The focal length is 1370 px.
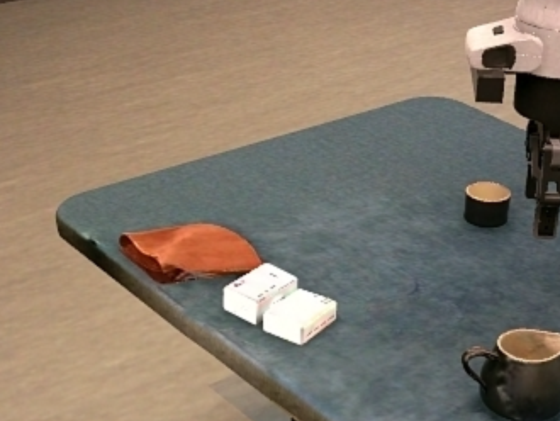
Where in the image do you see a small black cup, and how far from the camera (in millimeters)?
(482, 206), 1725 millimeters

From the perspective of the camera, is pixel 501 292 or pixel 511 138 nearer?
pixel 501 292

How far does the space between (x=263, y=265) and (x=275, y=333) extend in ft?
0.368

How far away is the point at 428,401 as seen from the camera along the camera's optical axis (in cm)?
138.9

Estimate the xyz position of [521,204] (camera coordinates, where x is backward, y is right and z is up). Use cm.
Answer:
(-180.8, 31.7, 0.8)

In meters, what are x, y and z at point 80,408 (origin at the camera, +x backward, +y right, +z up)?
(-2.659, -0.390, -0.387)

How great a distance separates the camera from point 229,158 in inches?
75.72

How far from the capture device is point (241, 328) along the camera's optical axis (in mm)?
1509

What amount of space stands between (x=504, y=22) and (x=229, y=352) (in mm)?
455

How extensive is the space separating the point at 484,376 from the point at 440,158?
62.1cm

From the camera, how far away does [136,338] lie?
9.503 ft

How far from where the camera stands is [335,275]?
1.622 m

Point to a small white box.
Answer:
(294, 323)

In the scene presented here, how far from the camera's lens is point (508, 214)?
1749mm

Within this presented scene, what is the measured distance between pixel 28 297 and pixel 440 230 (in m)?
1.523

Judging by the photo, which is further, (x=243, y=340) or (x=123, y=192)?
(x=123, y=192)

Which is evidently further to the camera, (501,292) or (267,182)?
(267,182)

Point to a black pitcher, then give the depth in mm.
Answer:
(533,374), 1331 mm

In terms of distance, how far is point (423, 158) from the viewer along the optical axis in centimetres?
193.6

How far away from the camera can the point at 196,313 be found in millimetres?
1537

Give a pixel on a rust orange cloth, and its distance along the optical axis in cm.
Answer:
(206,252), 162.3 cm
